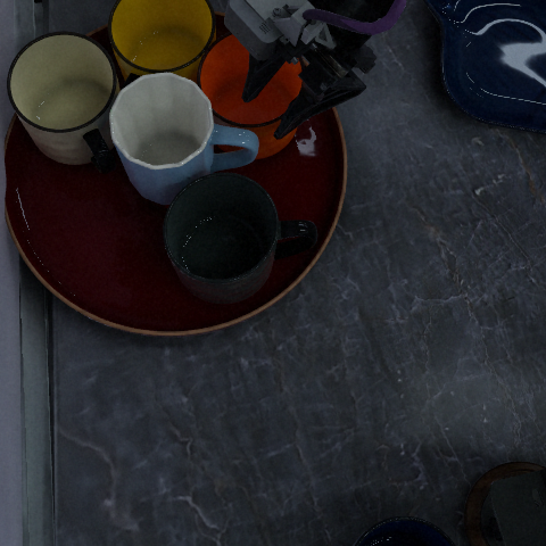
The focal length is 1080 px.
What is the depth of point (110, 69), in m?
0.91
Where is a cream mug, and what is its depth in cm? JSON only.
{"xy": [47, 75], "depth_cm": 95.1}
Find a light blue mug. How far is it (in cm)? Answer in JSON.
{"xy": [180, 132], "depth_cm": 95.4}
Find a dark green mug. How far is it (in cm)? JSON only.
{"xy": [201, 231], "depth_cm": 93.3}
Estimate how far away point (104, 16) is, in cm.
100.8
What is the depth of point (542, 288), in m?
0.93
